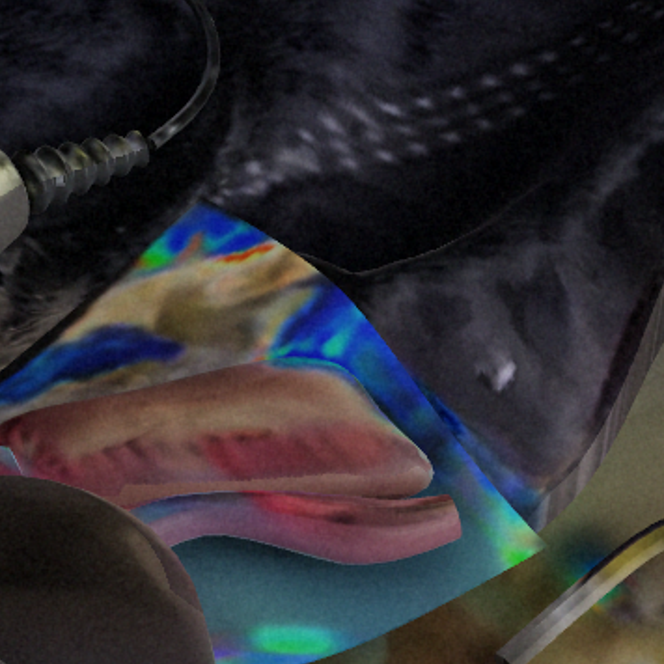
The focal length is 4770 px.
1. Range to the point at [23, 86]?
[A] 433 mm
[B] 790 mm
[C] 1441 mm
[B]
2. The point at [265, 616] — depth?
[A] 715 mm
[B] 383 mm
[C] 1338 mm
[A]
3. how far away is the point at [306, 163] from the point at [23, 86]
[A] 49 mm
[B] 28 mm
[A]
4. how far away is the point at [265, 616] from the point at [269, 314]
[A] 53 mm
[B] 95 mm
[A]
